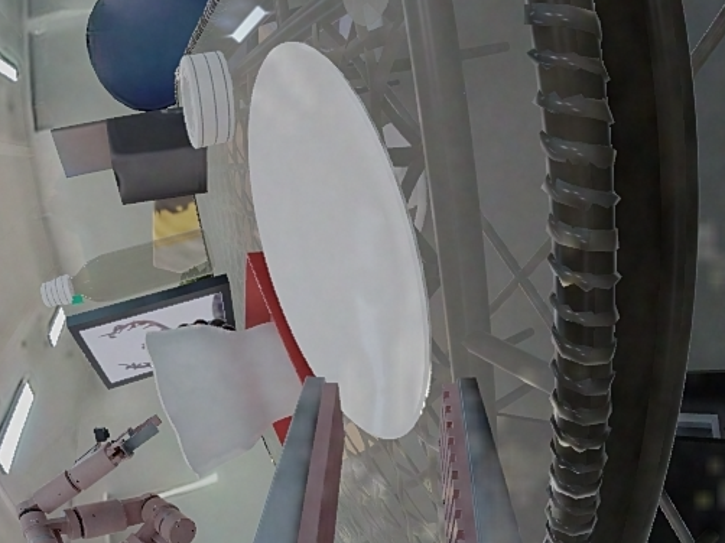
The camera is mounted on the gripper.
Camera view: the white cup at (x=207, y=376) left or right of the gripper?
Left, as far as I can tell.
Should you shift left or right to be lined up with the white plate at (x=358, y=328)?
Going by the photo, left.
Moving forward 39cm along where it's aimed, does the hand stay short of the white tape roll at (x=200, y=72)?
no
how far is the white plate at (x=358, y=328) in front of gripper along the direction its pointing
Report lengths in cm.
Around 7.8cm to go.
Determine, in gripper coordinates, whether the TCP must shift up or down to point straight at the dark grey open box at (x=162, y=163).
To aim directly at the dark grey open box at (x=162, y=163), the end effector must shift, in its own frame, down.
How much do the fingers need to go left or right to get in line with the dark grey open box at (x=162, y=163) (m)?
About 0.235m to the left.
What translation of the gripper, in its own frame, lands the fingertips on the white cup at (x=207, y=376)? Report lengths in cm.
In the end effector's own frame, reaching the white cup at (x=207, y=376) takes a move of 11.3cm to the left, 10.9cm down and 11.8cm forward.
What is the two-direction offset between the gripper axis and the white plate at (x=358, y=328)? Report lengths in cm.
Move the gripper 1.5cm to the left and 3.6cm down.
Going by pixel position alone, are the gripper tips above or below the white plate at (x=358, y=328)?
In the 2D image, the gripper tips are below the white plate at (x=358, y=328).
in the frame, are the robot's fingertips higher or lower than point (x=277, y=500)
In the frame, the robot's fingertips appear higher than point (x=277, y=500).
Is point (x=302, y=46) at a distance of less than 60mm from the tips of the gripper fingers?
no
